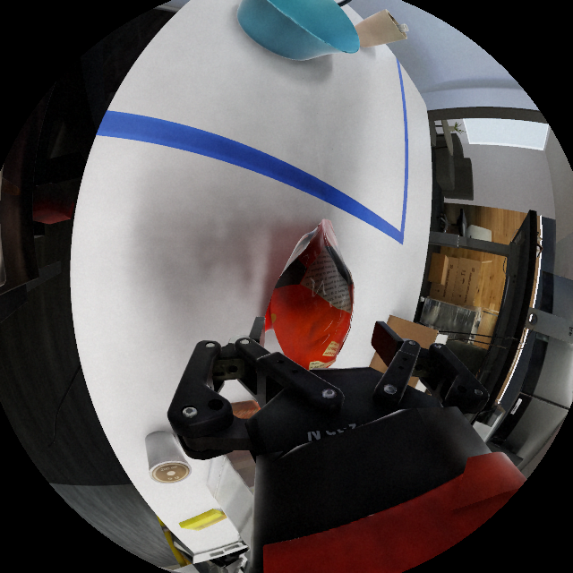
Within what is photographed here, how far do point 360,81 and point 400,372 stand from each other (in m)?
0.446

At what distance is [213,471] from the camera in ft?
0.665

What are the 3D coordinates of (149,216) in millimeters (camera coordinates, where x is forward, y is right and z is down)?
(133, -104, -54)

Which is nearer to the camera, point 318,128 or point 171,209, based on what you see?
point 171,209

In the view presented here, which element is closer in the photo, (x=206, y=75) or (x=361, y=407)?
(x=361, y=407)

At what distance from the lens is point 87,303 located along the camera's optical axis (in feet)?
0.368

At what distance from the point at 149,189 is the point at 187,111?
77mm

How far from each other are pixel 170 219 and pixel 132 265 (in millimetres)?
47

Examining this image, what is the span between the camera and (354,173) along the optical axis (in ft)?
0.876

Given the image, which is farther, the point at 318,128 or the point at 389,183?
the point at 389,183

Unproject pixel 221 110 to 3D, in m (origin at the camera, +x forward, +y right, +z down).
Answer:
(0.141, -0.059, -0.160)

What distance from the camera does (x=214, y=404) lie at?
0.068 m

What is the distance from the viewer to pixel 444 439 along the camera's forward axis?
27mm

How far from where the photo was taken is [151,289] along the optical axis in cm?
14.6

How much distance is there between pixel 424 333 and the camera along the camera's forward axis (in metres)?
0.367

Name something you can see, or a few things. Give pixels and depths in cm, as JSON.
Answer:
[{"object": "small tapered container", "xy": [166, 455], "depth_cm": 13.5}, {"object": "yellow block", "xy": [213, 515], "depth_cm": 22.4}, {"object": "red snack bag", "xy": [320, 323], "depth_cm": 16.7}]

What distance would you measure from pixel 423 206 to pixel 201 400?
25.74 inches

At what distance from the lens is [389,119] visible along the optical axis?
312 mm
